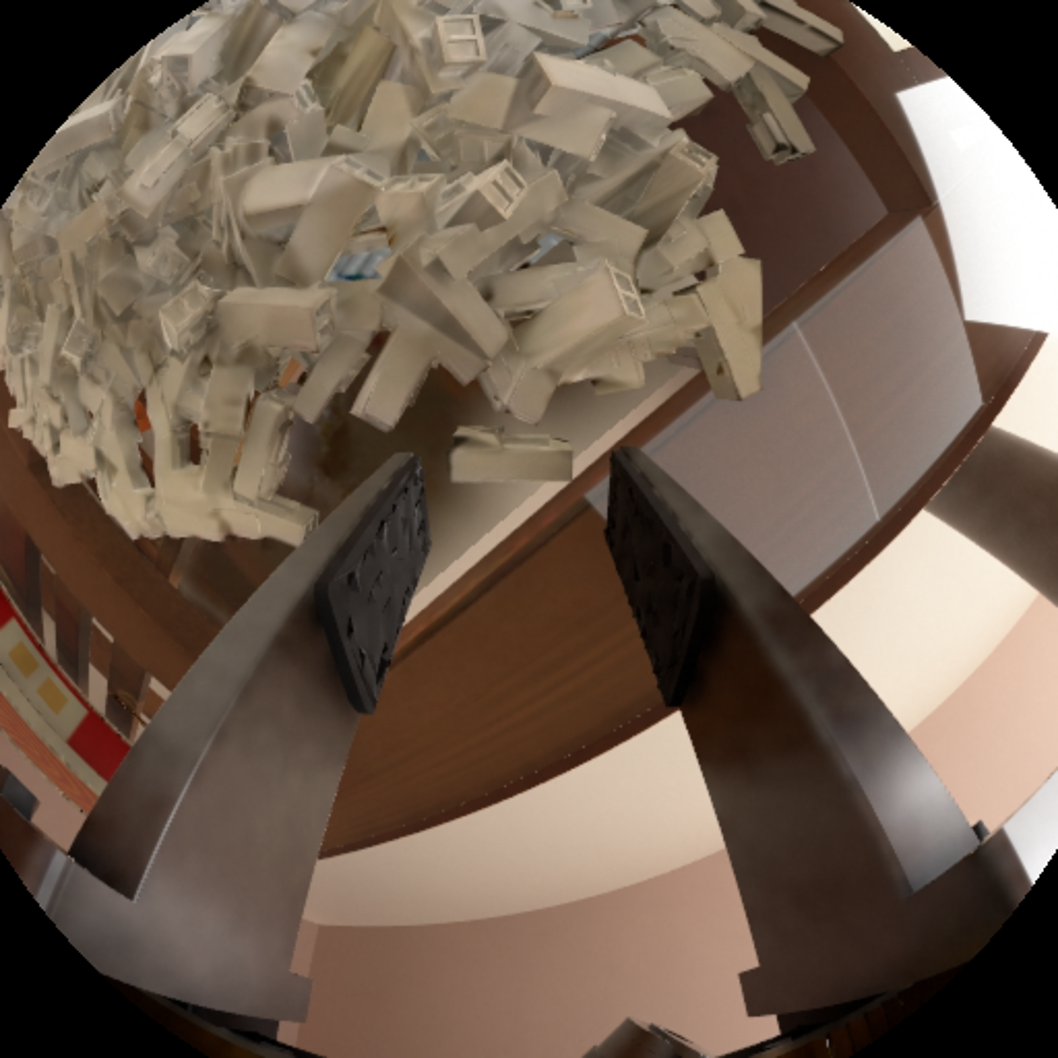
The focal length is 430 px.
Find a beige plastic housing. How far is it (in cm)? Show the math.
Position in the image: (474, 463)
Endpoints: (446, 454), (572, 454)
Size in pixels = 572 − 446 = 126 px
Physical size ≈ 2.8 cm
Depth = focal length × physical size / size in pixels = 430 × 2.8 / 126 = 9.6 cm
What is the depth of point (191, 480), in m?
0.092
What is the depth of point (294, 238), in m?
0.060
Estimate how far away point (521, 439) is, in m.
0.094
